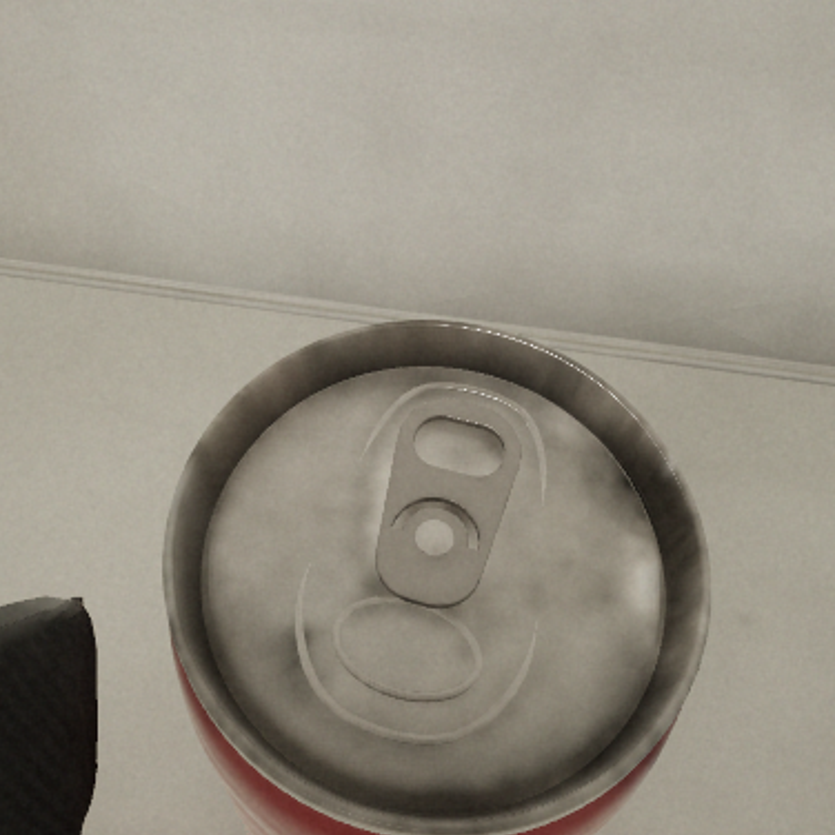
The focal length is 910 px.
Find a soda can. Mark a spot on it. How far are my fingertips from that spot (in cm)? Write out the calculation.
Where the fingertips would meet: at (470, 707), depth ≈ 9.3 cm
Soda can: at (418, 596), depth ≈ 8.9 cm
Ahead = object depth − fingertip depth = 8.9 − 9.3 = -0.4 cm
Right of the fingertips ≈ -0.5 cm
Down from the fingertips ≈ -1.2 cm
Total distance = √(ahead² + right² + down²) = √((-0.4)² + (-0.5)² + (-1.2)²) = 1.4 cm
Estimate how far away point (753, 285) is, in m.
0.27
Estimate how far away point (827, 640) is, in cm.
23.4
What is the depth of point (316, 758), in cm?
8.2
